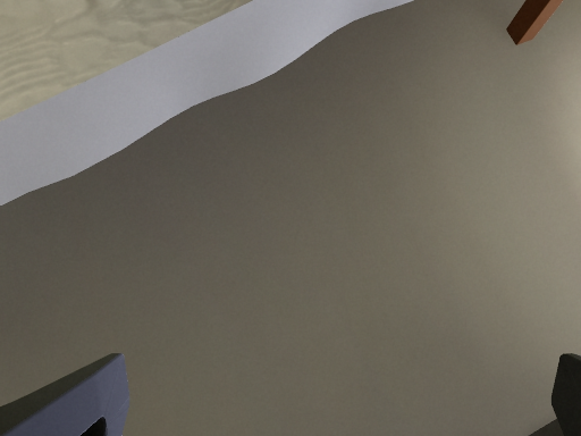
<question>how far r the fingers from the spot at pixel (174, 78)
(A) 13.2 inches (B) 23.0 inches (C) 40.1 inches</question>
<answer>A</answer>
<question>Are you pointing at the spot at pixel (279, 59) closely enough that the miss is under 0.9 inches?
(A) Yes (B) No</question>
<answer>B</answer>
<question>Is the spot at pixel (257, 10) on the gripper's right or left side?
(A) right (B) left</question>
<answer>B</answer>
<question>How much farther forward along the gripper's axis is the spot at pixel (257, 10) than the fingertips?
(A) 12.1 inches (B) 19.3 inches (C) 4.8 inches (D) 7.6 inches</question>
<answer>A</answer>
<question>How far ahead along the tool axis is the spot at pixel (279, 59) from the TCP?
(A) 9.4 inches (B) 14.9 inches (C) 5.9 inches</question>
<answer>B</answer>
